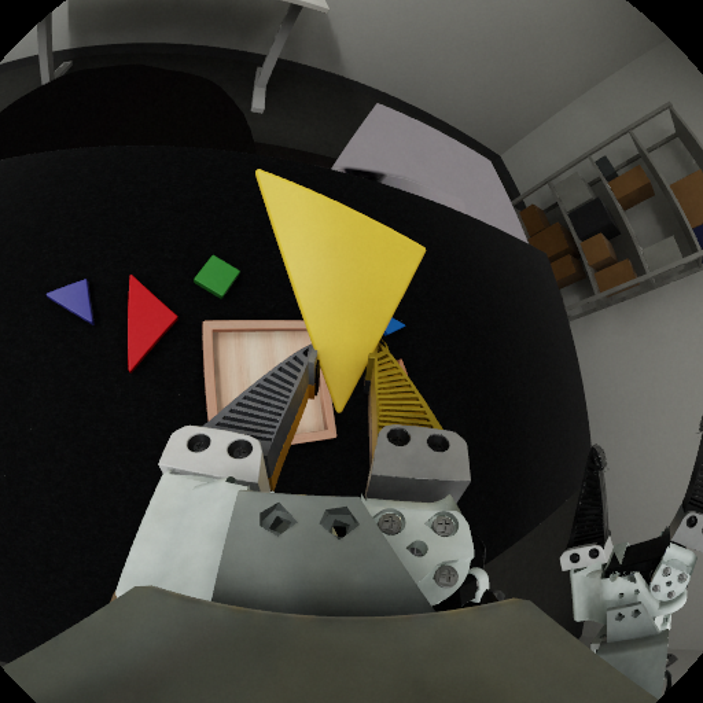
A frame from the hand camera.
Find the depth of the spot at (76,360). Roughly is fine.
Roughly 21 centimetres
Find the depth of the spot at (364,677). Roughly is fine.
Roughly 1 centimetre
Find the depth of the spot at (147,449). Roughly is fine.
Roughly 23 centimetres
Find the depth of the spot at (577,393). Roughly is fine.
Roughly 63 centimetres
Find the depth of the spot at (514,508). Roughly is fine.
Roughly 42 centimetres
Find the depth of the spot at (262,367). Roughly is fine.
Roughly 30 centimetres
